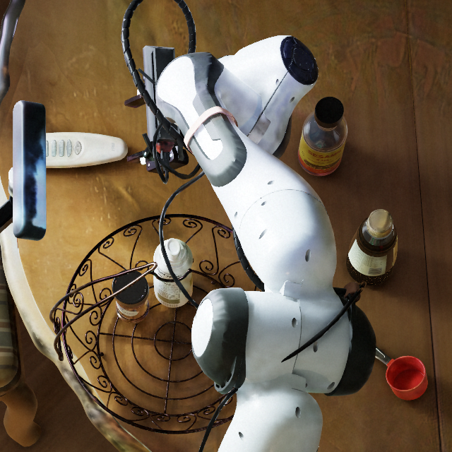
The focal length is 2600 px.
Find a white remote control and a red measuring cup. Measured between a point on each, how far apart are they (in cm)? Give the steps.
White remote control: pixel (75, 143), depth ≈ 364.8 cm
Red measuring cup: pixel (407, 384), depth ≈ 355.1 cm
Gap in the image plane ≈ 56.4 cm
Depth gap = 364.8 - 355.1 = 9.7 cm
Straight-line distance = sqrt(gap in the image plane^2 + depth gap^2) = sqrt(56.4^2 + 9.7^2) = 57.2 cm
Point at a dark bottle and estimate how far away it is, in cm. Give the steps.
Pixel: (366, 258)
Opposite edges: (349, 246), (396, 258)
Apparent size = sqrt((396 - 349)^2 + (258 - 246)^2) = 49 px
True size ≈ 6.5 cm
Depth = focal length * true size / apparent size = 2600 * 6.5 / 49 = 344.9 cm
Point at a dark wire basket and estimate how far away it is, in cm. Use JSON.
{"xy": [68, 294], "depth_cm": 332.7}
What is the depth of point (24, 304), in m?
3.614
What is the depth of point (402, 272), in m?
3.606
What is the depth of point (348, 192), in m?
3.640
